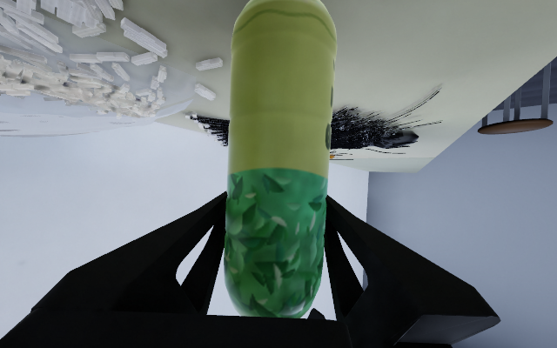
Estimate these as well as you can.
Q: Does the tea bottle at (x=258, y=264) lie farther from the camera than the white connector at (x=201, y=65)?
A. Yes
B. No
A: B
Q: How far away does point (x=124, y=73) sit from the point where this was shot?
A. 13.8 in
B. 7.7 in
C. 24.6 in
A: B
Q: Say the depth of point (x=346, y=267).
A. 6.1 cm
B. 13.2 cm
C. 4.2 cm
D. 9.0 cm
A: D
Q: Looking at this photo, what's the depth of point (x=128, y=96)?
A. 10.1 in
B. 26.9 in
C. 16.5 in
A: A
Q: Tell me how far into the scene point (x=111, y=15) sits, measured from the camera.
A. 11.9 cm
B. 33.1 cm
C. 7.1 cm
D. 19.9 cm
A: A
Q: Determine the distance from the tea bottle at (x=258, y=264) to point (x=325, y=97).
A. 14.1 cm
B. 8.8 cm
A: B
